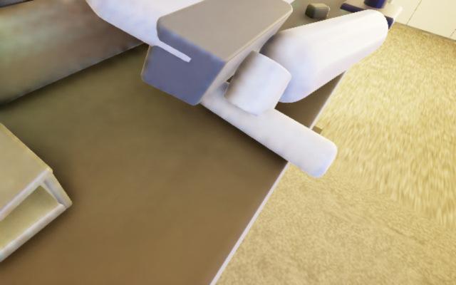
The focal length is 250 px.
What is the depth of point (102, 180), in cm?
9.0
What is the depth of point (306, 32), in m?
0.112
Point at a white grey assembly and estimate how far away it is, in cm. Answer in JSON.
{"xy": [214, 50], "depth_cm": 7.8}
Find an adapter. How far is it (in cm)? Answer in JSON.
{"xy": [321, 12], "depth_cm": 23.6}
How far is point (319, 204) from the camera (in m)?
0.977
